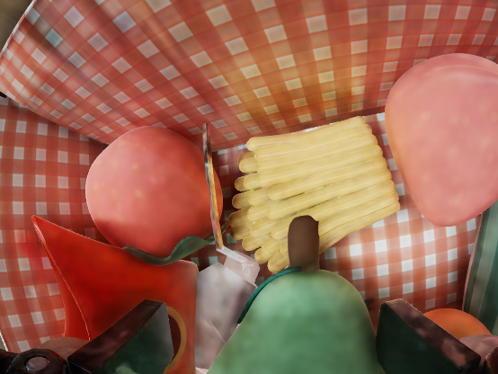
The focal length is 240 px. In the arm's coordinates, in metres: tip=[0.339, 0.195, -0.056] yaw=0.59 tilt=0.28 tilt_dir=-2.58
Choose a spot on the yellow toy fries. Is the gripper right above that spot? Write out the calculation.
Yellow toy fries: at (332, 190)
Going straight down, the gripper lands at: (292, 293)
Error right in the image ≈ 0.016 m
Error up in the image ≈ 0.044 m
Image right, in the arm's axes = (cos(yaw), sin(yaw)) = (cos(0.59), sin(0.59)) = (0.831, 0.556)
Image up, in the arm's axes = (-sin(yaw), cos(yaw)) = (-0.556, 0.831)
Move = error right · image right + error up · image up = 0.016 · (0.831, 0.556) + 0.044 · (-0.556, 0.831) = (-0.011, 0.045) m
New position = tip + move = (0.339, 0.195) + (-0.011, 0.045) = (0.328, 0.240) m
Length of the move = √((-0.011)² + 0.045²) = 0.046 m
Lined up (within 0.02 m)? 0.046 ≥ 0.02, so no
